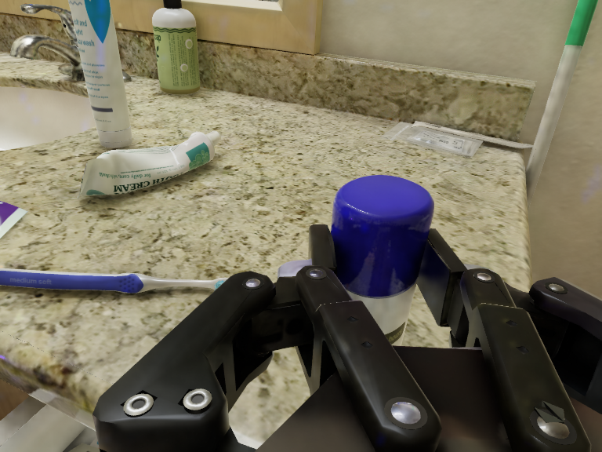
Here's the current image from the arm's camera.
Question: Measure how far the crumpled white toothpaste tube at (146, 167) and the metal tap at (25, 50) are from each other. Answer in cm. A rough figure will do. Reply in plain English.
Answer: That's roughly 42 centimetres.

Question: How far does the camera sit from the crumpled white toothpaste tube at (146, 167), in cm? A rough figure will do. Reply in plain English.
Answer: The camera is 40 centimetres from the crumpled white toothpaste tube at (146, 167).

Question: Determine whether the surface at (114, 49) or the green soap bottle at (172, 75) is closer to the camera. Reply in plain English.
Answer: It's the surface at (114, 49).

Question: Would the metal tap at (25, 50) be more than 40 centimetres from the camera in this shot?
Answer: yes

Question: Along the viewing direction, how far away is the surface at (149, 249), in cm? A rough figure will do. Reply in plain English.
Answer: I'd estimate 32 centimetres.

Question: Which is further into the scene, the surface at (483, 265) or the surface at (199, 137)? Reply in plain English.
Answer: Probably the surface at (199, 137).

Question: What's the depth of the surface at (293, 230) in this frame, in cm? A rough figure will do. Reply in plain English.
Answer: 36 centimetres or so.

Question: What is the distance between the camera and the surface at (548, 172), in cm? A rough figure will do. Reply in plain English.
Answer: Roughly 61 centimetres.

